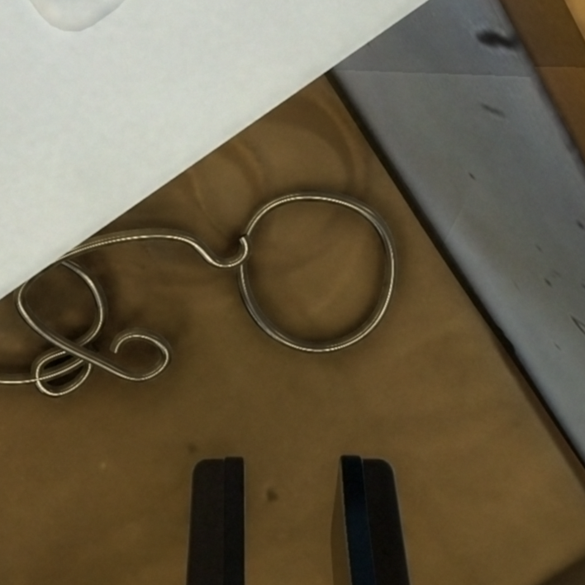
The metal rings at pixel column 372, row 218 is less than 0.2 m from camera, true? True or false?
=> True
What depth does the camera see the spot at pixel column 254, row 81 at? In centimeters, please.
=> Approximately 7.4 cm
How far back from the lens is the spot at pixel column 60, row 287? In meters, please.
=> Approximately 0.172 m
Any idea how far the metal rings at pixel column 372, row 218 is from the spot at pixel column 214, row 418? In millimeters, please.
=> Approximately 54 mm
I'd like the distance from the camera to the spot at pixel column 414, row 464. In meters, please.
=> Approximately 0.184 m
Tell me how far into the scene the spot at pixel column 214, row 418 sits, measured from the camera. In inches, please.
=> Approximately 7.2 in
